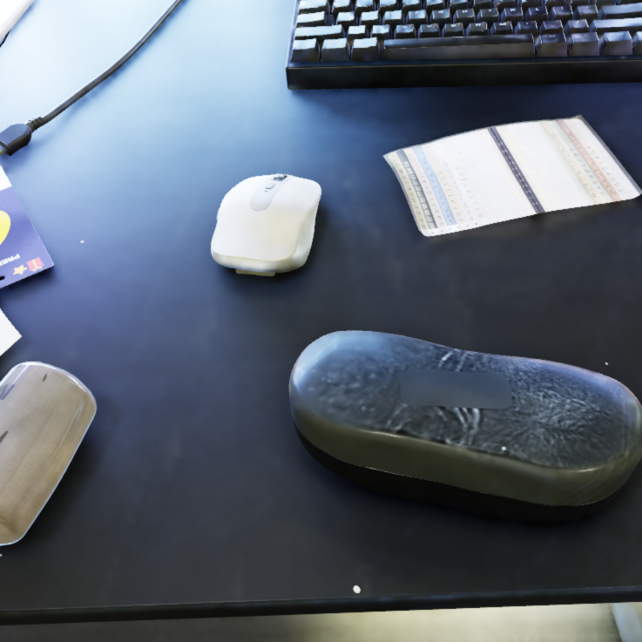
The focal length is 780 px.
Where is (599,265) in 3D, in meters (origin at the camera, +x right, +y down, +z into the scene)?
(0.169, -0.034, 0.475)

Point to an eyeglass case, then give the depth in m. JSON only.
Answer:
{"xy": [538, 422], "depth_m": 0.348}

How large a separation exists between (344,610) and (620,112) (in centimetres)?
41.7

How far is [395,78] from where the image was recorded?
2.022ft

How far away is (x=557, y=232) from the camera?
498mm

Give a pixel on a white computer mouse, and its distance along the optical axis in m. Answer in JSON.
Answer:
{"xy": [263, 213], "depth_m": 0.482}

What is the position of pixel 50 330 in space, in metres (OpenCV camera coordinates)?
(-0.164, 0.006, 0.475)

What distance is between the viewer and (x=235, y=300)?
18.89 inches

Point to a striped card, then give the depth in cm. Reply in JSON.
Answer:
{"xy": [531, 162], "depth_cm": 54.0}

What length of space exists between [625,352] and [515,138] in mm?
198

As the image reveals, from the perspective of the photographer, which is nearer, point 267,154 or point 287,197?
point 287,197

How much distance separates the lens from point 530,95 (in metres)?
0.602

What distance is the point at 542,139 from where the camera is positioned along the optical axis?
0.557 metres

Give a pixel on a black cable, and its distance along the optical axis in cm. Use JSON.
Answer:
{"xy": [18, 140], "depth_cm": 59.9}

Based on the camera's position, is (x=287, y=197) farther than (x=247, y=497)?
Yes

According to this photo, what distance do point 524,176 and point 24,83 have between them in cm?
43.1

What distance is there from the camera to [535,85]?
61.0 centimetres

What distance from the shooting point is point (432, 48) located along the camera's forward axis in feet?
1.978

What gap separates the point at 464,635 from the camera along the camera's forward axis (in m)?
1.045

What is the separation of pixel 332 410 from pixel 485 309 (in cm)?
14.1

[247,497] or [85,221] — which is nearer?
[247,497]
